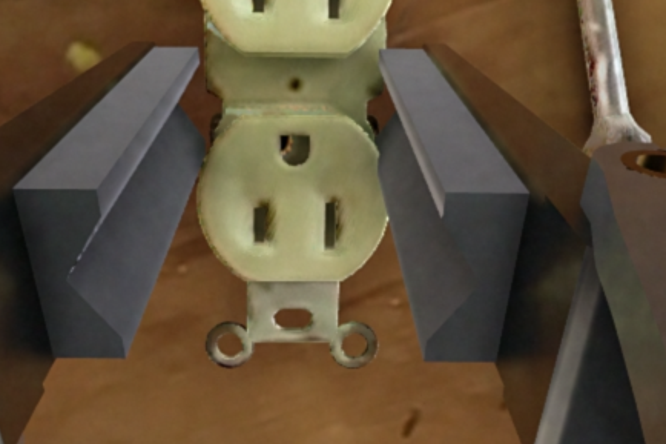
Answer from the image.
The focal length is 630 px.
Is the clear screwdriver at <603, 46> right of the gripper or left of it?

Right

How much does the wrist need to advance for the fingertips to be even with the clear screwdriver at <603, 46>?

2.0 cm

